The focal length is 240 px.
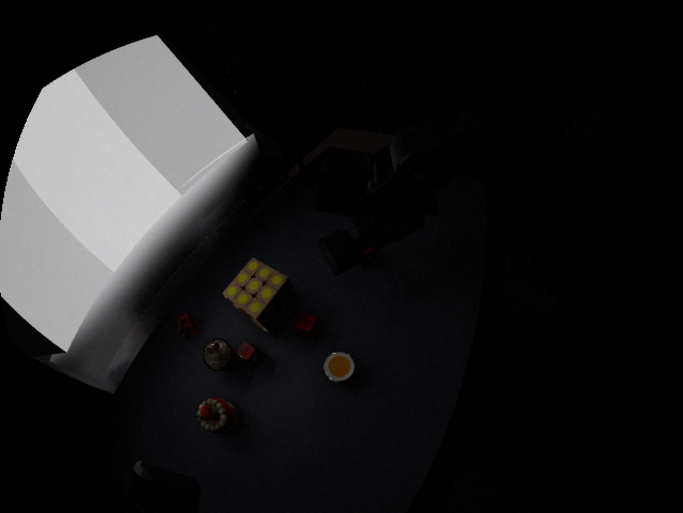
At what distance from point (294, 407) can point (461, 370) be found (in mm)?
286

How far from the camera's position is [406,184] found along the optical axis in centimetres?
21.5

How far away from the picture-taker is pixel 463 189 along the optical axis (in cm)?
61.3

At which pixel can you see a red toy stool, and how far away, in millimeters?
(308,328), 367 millimeters

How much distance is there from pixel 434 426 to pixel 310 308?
30.6cm

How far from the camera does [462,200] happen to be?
0.584 m

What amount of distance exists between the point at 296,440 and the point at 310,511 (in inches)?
5.21

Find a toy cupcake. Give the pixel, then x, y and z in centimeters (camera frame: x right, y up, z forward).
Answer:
(215,360), at (-20.6, -17.0, 32.2)

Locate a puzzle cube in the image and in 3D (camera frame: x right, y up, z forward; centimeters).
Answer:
(270, 294), at (-11.1, -5.9, 35.6)

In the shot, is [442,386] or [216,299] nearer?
[442,386]

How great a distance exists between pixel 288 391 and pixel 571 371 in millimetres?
1594

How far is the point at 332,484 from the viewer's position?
0.241 meters

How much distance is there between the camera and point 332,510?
21.1 centimetres

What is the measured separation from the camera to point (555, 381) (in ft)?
2.641

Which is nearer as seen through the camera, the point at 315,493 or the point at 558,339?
the point at 315,493

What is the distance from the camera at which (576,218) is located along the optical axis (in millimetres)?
239

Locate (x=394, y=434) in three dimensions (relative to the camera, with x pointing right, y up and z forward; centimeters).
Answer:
(8.1, -27.4, 28.7)

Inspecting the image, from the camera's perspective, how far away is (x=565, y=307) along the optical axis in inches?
41.30

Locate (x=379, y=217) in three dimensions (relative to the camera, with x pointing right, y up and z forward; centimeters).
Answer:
(4.7, 4.9, 29.1)

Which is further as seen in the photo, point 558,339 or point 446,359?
point 558,339
